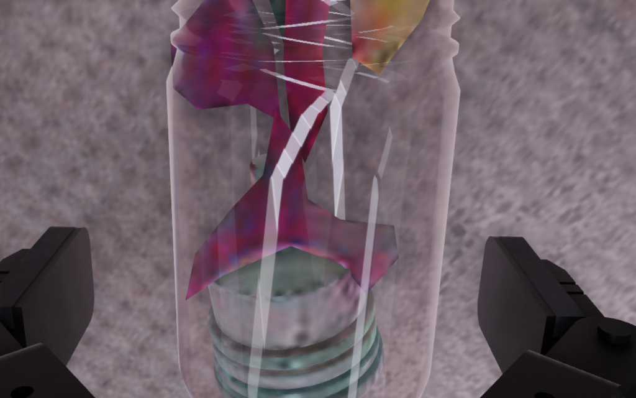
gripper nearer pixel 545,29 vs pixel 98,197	Pixel 98,197.
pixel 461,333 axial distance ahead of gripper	1.0 inches.
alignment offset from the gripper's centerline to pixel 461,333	Right by 1.9 inches, down by 1.4 inches.
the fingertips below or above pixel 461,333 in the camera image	Above.
